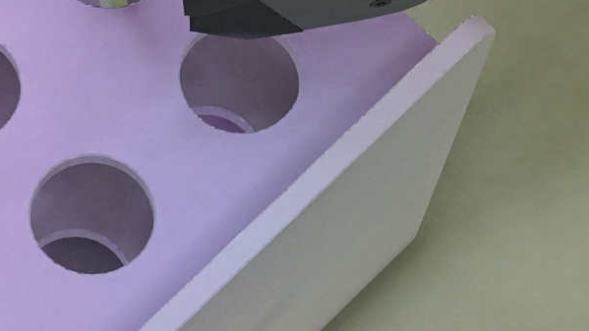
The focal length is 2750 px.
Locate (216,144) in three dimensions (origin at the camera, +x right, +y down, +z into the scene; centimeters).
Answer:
(-1.6, -0.4, 57.2)

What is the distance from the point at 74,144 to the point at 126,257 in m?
0.075

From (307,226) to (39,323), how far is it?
5.8cm

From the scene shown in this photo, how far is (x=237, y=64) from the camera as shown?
657 millimetres

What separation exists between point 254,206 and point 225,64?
0.095 m

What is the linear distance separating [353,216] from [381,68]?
3.3 centimetres

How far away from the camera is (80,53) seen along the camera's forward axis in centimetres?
57.6

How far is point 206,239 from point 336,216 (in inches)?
1.11

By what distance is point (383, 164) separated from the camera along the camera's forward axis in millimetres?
571

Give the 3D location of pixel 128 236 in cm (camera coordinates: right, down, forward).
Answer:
(-3.9, 1.7, 64.1)

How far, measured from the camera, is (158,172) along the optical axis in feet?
1.867

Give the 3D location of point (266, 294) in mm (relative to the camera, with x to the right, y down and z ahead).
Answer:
(-6, 27, 576)

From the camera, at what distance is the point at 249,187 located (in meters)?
0.570

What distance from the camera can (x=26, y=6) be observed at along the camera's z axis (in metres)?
0.578

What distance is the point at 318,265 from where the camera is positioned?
23.67 inches

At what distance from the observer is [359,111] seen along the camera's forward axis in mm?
577

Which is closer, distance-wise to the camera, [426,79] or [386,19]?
[426,79]

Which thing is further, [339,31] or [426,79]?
[339,31]

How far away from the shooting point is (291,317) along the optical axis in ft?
2.056

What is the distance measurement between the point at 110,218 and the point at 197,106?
0.114 ft
